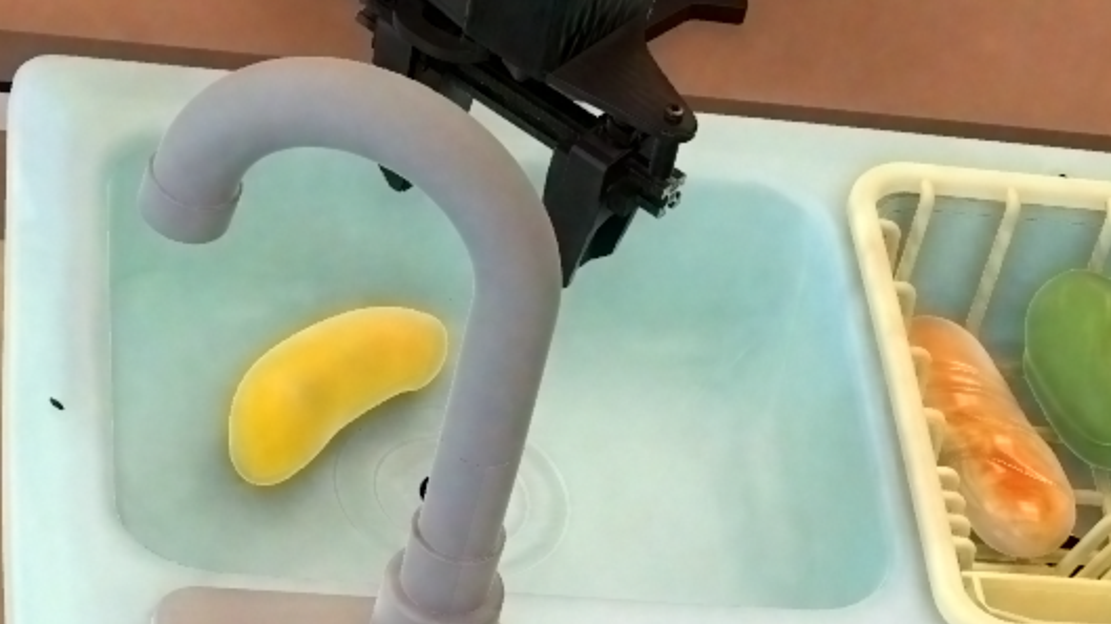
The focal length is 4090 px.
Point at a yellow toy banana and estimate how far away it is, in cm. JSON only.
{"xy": [358, 364], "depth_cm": 110.8}
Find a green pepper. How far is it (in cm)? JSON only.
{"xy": [1095, 398], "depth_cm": 114.6}
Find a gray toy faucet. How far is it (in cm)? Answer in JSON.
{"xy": [429, 585], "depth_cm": 93.8}
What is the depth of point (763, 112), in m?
1.362
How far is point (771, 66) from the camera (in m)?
1.372
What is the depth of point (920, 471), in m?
1.078
